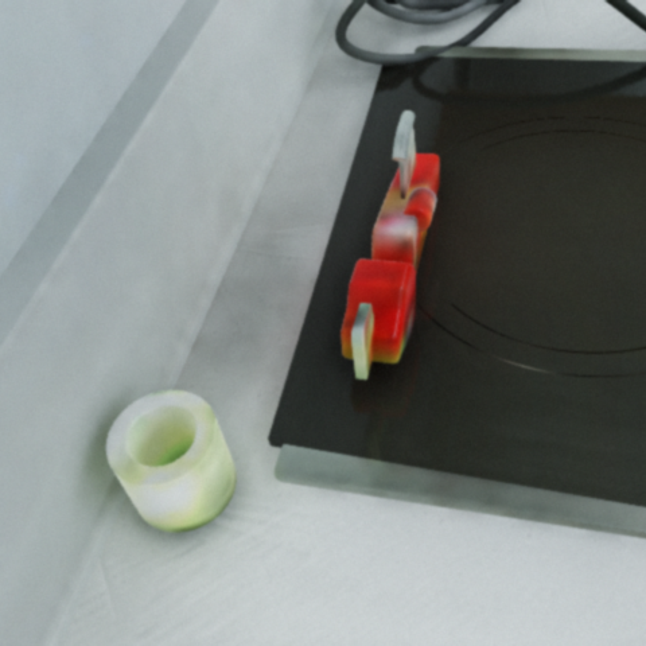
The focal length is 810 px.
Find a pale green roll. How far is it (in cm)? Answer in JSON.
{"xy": [168, 460], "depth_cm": 33.3}
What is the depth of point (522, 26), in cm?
51.8
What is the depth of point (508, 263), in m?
0.379
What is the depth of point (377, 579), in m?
0.292
